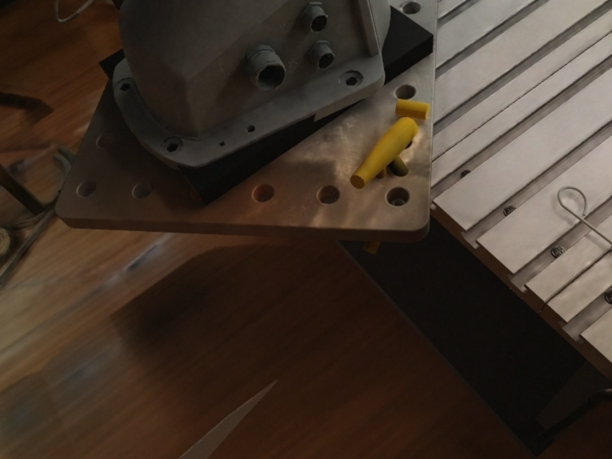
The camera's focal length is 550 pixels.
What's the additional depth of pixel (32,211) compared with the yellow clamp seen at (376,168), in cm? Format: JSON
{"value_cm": 103.2}

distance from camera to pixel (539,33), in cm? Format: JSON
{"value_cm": 42.4}

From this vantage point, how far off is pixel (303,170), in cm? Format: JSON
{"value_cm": 37.8}

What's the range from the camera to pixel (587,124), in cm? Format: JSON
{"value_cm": 37.5}

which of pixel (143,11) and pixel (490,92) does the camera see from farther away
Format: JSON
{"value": "pixel (490,92)"}

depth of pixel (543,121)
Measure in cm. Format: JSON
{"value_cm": 38.3}

